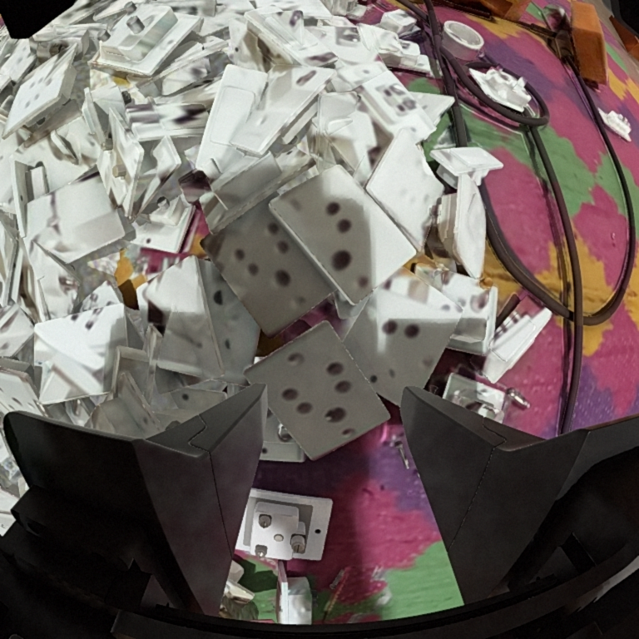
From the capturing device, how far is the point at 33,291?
12.5 cm

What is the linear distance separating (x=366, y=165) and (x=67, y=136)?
165 mm

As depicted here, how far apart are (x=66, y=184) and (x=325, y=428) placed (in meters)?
0.191

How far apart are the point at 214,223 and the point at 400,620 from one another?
14.7 cm

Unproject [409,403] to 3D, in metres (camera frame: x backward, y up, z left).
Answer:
(-0.098, -0.027, -0.029)

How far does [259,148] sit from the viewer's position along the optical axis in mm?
119

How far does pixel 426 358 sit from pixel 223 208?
0.386ft

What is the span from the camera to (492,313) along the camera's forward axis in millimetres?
171

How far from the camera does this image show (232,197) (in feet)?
0.429

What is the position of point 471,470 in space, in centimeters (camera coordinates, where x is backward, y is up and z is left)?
(-6.2, -3.5, -3.5)

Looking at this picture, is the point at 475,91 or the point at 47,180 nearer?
the point at 47,180

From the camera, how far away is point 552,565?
0.032m

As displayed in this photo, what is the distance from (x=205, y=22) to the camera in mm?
121

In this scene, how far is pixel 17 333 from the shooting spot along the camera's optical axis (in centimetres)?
12.5

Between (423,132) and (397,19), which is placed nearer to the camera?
(423,132)

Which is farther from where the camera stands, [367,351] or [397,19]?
[397,19]

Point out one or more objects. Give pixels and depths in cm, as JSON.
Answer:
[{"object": "socket", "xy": [317, 392], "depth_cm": 13.5}, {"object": "black power cable", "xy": [477, 92], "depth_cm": 17.3}, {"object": "wooden box", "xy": [584, 75], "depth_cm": 21.4}]

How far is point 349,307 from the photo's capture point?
15.6cm
